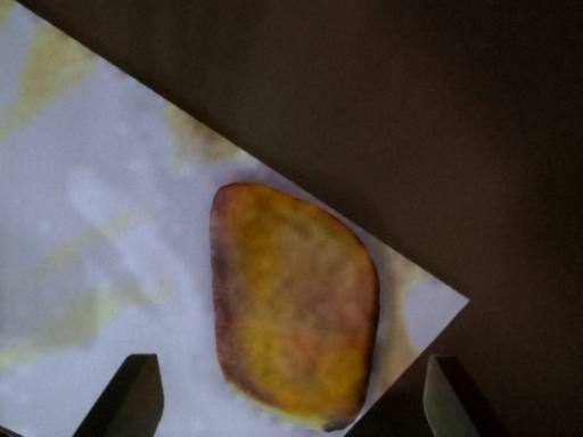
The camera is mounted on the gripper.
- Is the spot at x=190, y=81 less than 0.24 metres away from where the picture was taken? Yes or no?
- Yes
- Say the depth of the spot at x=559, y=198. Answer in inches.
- Approximately 4.4 inches
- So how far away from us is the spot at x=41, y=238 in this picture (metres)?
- Approximately 0.113 metres
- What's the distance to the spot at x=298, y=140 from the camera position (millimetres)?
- Approximately 106 millimetres
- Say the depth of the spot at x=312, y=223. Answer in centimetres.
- Approximately 10.6 centimetres
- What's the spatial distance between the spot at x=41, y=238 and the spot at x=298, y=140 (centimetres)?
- Approximately 9.8 centimetres
